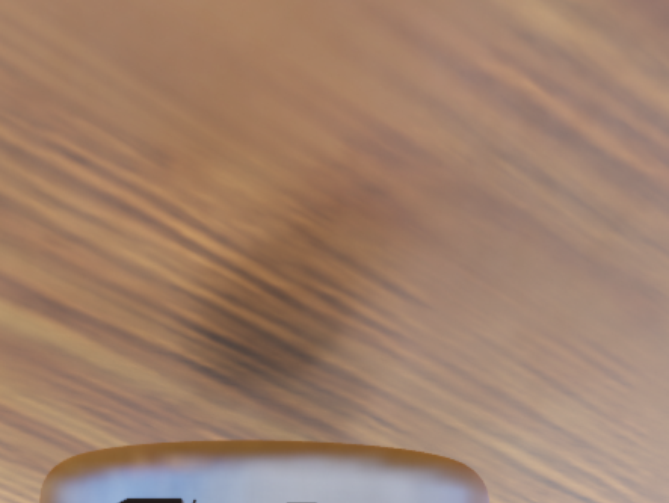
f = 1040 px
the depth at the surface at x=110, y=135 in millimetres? 212
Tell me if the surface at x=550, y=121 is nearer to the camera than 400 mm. yes
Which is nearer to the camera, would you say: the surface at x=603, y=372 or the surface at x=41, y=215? surface at x=41, y=215
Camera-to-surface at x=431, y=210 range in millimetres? 229
